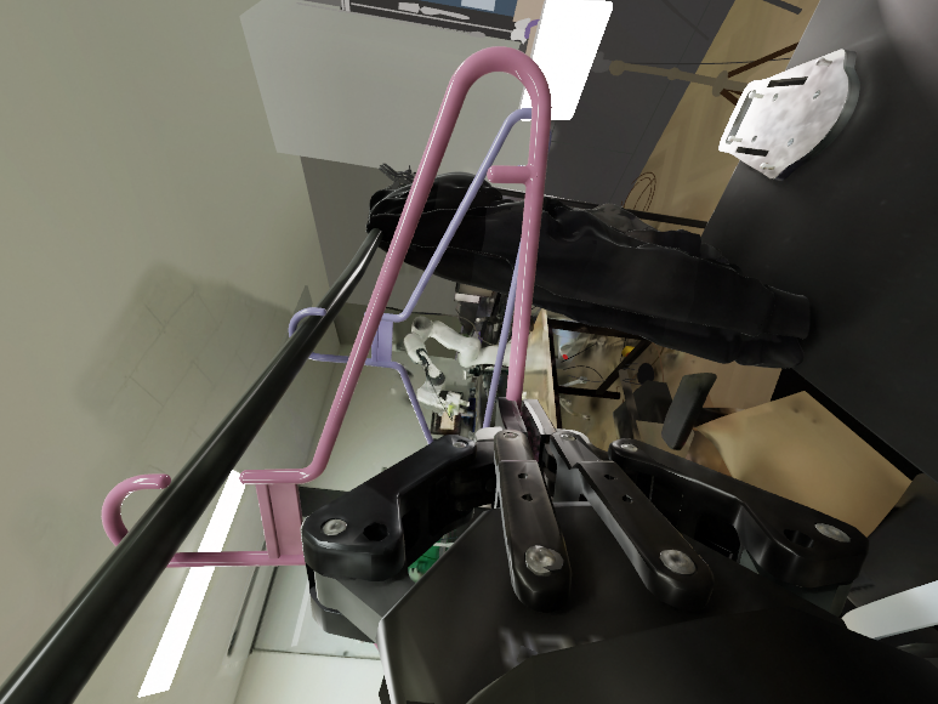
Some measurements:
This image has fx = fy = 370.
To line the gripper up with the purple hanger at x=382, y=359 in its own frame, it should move 10 cm left and 2 cm down.
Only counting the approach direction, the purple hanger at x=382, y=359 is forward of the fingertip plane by 19 cm.
